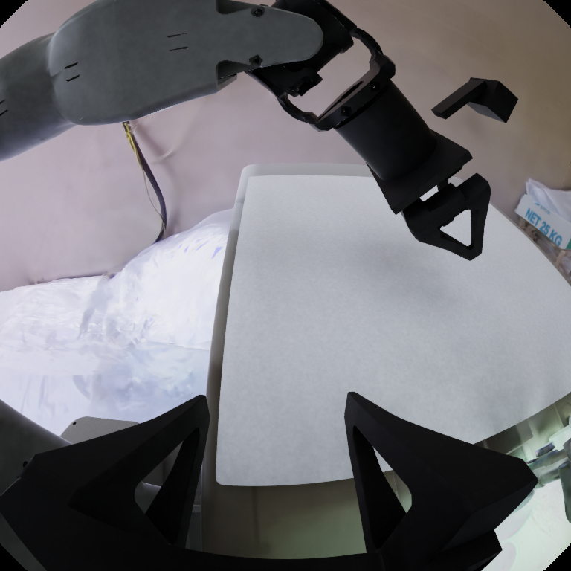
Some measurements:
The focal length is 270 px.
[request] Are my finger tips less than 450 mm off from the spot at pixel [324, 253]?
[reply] Yep.
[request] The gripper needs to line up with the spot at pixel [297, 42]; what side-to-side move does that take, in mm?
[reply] 10 mm right.
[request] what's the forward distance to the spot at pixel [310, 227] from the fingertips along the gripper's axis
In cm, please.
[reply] 21.9 cm.
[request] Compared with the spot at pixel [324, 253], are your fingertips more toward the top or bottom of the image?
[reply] Bottom.
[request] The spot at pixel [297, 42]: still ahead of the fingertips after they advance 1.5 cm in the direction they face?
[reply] Yep.
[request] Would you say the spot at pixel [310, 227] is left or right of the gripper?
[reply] Right.
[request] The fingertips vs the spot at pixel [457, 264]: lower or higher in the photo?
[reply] Lower.
